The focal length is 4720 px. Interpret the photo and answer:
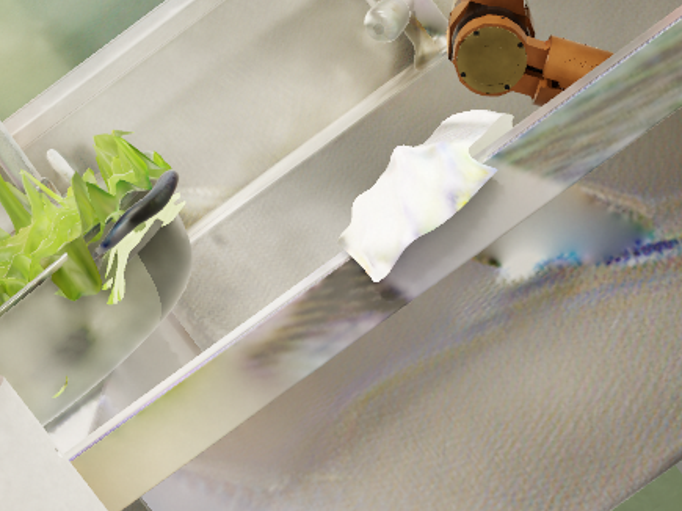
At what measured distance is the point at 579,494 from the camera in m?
2.783

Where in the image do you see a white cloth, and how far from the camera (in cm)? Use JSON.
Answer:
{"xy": [431, 170], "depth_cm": 265.2}

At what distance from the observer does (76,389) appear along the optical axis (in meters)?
2.907

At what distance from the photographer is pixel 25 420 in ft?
7.251

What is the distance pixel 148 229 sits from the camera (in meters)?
2.930

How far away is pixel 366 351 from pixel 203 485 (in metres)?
0.127

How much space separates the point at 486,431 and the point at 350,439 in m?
0.080

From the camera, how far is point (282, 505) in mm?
2791

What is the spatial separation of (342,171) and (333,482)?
1.360ft

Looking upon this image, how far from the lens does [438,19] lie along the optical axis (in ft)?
10.334

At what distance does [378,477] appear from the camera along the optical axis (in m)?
2.785

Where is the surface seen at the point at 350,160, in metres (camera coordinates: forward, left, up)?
(3.153, -0.006, 0.063)

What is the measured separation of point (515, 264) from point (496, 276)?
0.52 inches

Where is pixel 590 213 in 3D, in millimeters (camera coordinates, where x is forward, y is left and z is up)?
(2744, -145, 24)

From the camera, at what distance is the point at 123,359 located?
2.929 m
